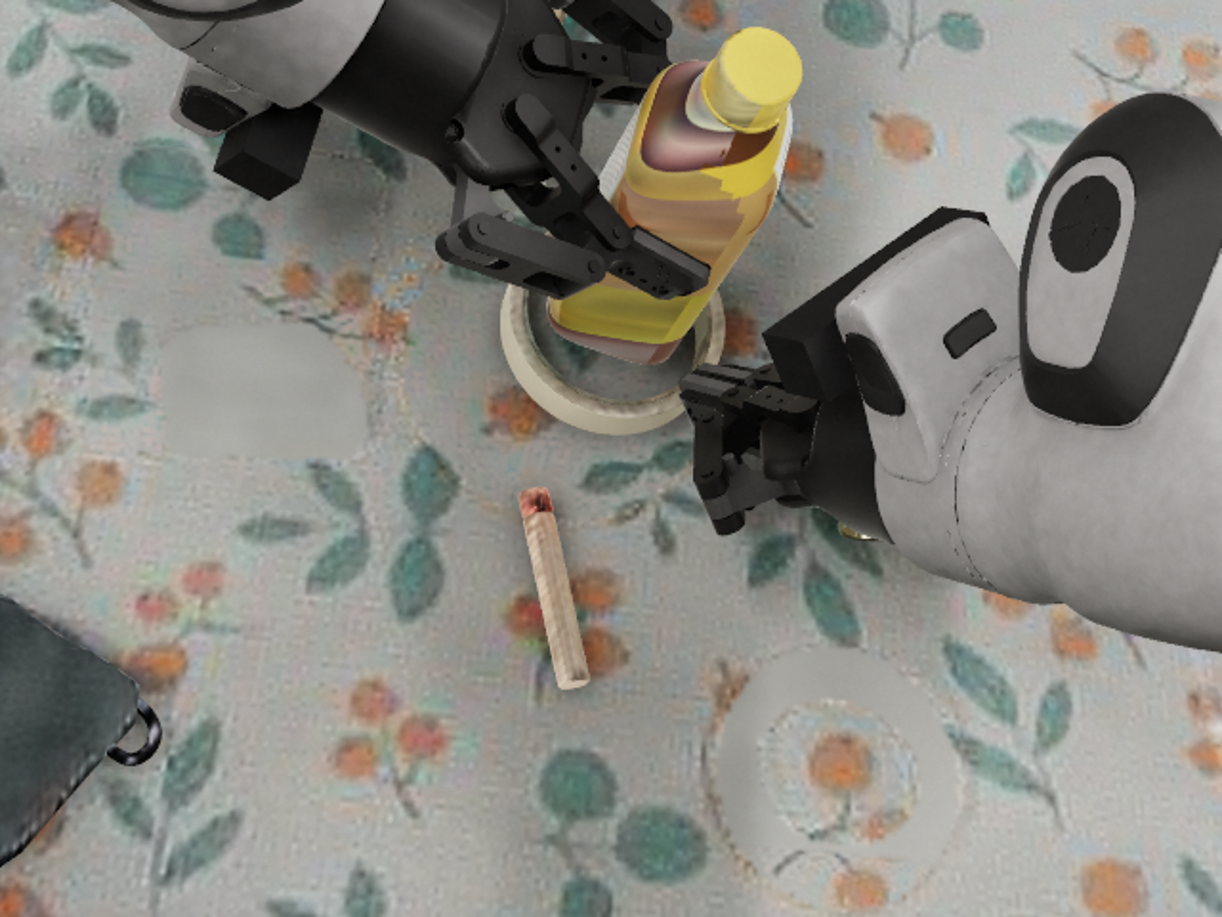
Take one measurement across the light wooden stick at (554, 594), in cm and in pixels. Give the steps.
Real size ≈ 8.5 cm
Endpoints: (532, 487), (574, 687)
Size in pixels = √((574 - 532)² + (687 - 487)²) = 204 px
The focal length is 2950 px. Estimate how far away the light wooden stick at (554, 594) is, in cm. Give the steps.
Depth = focal length · real size / size in pixels = 2950 · 8.5 / 204 = 122.9 cm
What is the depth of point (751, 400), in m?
1.147
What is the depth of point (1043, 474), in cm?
97.4
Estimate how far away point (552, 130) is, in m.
1.080
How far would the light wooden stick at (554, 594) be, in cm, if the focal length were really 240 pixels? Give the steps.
Depth = focal length · real size / size in pixels = 240 · 8.5 / 204 = 10.0 cm
